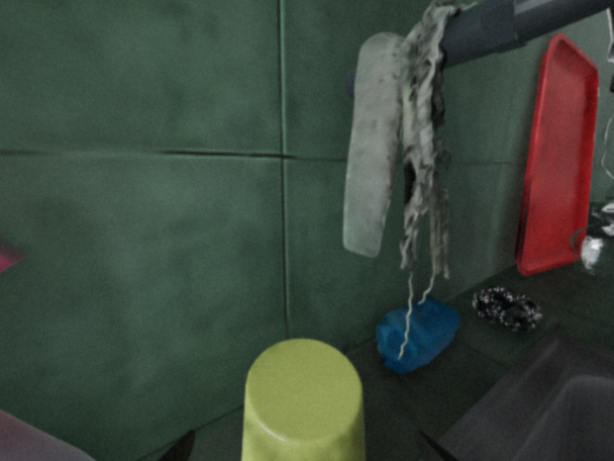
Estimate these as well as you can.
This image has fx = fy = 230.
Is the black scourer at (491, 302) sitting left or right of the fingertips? Right.
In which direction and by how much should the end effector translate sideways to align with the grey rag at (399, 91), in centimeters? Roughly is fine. Right 6 cm.
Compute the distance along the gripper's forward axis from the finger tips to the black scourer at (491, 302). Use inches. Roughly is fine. About 7 in.
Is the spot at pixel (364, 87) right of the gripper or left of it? Right.
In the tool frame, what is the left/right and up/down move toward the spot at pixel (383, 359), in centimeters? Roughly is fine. Right 9 cm, down 4 cm.
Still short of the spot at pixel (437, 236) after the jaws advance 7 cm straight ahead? Nope.
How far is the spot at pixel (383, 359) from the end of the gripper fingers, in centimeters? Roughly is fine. About 16 cm.
